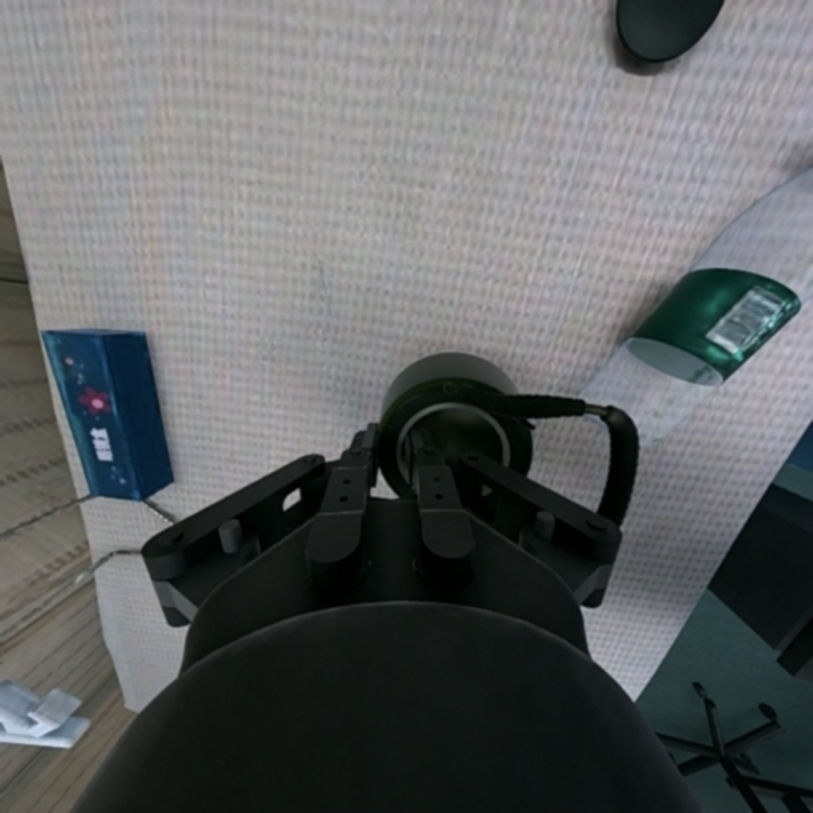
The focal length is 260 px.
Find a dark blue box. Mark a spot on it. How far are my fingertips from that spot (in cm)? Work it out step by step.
Where the fingertips would meet: at (392, 443), depth ≈ 15.6 cm
Dark blue box: at (117, 428), depth ≈ 24.6 cm
Ahead = object depth − fingertip depth = 24.6 − 15.6 = 9.0 cm
Right of the fingertips ≈ -26.3 cm
Down from the fingertips ≈ 0.0 cm
Total distance = √(ahead² + right² + down²) = √(9.0² + (-26.3)² + 0.0²) = 27.8 cm
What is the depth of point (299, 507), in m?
0.11
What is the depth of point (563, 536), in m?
0.08
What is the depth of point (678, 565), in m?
0.28
